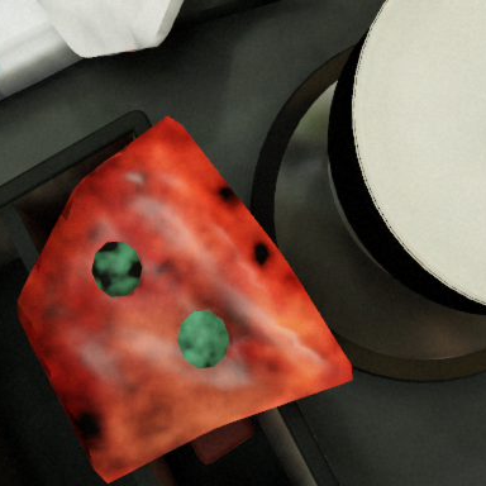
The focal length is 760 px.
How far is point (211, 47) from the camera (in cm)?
27.0
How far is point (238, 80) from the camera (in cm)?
27.0
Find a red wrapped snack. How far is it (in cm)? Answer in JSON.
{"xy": [203, 305], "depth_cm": 17.3}
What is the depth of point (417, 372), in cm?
25.1
